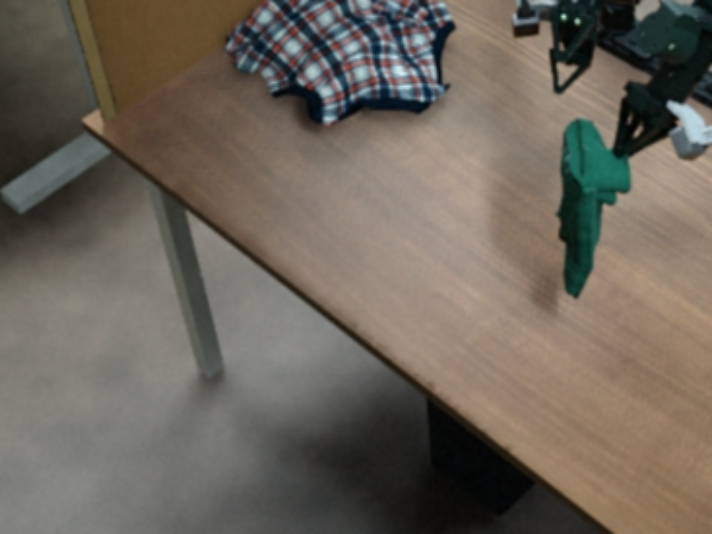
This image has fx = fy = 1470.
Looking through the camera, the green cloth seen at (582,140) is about 6.7ft away.
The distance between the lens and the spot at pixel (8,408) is 10.2ft.
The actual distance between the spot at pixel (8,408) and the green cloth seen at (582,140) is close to 5.2ft.
